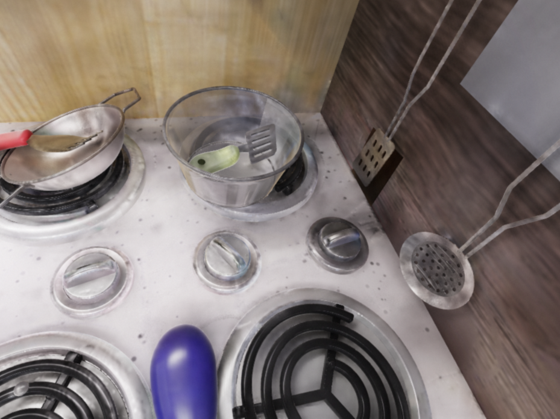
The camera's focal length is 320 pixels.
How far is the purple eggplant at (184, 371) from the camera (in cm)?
17.2
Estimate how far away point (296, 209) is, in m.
0.29
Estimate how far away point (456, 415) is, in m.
0.21
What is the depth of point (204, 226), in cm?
26.6
